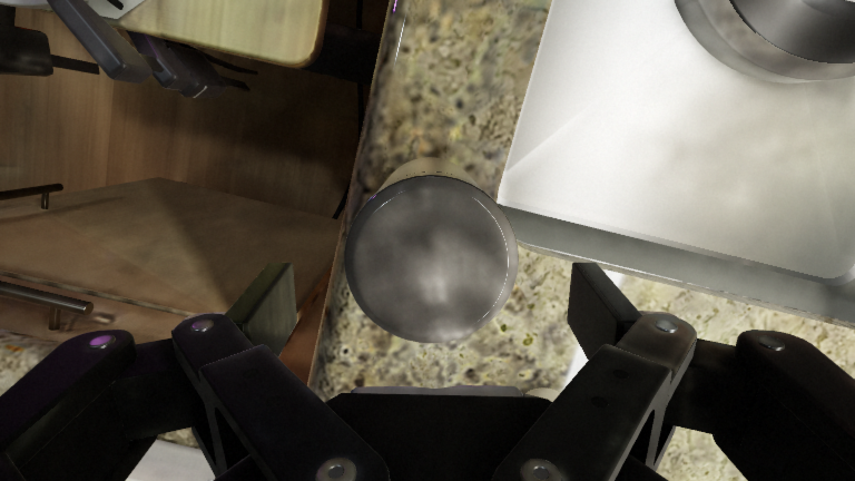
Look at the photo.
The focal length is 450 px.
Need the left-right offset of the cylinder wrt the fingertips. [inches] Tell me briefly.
0.3 inches left, more or less.
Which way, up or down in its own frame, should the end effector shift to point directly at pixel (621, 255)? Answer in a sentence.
Move down.
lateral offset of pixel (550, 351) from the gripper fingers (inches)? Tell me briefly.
Looks like 3.4 inches right.
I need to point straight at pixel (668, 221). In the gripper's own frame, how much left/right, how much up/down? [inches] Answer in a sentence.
Shift 9.3 inches right and 2.8 inches down.
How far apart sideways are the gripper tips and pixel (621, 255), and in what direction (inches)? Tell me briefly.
Roughly 6.2 inches right for pixel (621, 255).
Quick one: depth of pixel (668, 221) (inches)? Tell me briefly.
Roughly 17.6 inches from the viewpoint.
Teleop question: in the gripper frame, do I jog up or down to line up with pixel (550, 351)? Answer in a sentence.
Move down.
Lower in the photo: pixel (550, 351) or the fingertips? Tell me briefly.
Pixel (550, 351) is lower in the photo.
